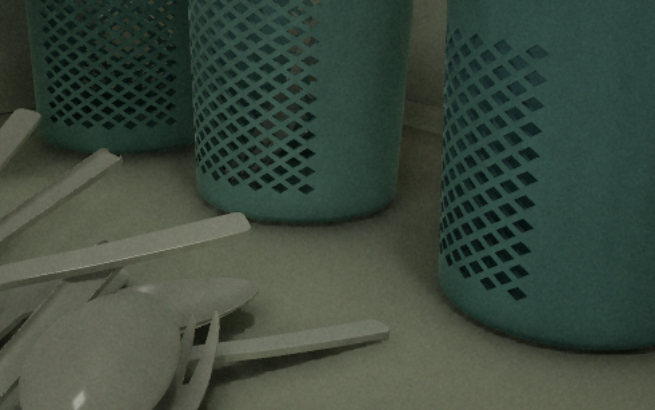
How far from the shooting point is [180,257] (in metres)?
0.331

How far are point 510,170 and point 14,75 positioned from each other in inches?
13.25

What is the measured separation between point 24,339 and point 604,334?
0.518 ft

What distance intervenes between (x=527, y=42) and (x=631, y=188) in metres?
0.049

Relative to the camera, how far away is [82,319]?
0.212 m

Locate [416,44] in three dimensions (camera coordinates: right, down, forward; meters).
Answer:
(0.049, -0.088, 0.511)

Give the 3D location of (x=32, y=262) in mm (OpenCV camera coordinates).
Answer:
(-73, 14, 232)

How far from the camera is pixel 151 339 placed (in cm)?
21.2

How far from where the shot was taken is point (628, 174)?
25.1 centimetres

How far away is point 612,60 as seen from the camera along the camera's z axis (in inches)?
9.45

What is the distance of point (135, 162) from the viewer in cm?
43.6

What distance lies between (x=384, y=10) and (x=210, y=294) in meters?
0.128

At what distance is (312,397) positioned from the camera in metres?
0.246

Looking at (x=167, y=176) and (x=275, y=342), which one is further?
(x=167, y=176)

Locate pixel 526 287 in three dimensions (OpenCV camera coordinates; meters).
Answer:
(0.057, 0.024, 0.270)

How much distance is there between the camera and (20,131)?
323 mm

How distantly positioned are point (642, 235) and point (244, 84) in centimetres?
21.3

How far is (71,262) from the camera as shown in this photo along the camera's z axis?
233 millimetres

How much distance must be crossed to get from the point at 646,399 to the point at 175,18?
274 mm
